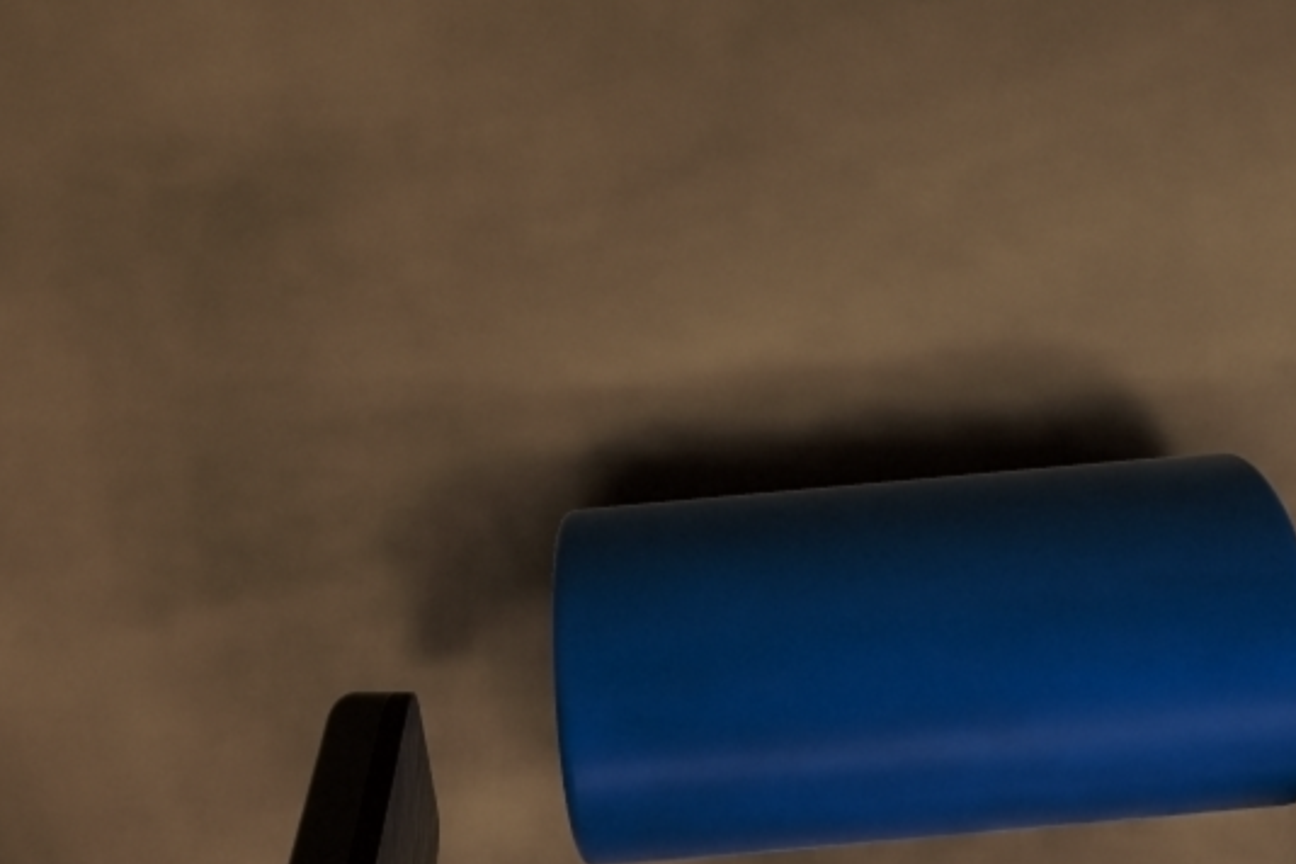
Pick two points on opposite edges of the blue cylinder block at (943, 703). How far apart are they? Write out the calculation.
True span ≈ 2.8 cm
Endpoints: (923, 478), (955, 834)
Apparent span = √((955 − 923)² + (834 − 478)²) = 357 px
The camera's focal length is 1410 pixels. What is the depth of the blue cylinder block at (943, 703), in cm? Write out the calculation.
Distance from the camera = focal length × true span ÷ apparent span = 1410 × 2.8 ÷ 357 = 11.1 cm
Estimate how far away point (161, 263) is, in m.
0.122
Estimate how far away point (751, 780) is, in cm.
10.5
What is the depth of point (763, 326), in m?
0.125
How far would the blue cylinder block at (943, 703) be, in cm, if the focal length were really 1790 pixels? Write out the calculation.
Distance from the camera = focal length × true span ÷ apparent span = 1790 × 2.8 ÷ 357 = 14.0 cm
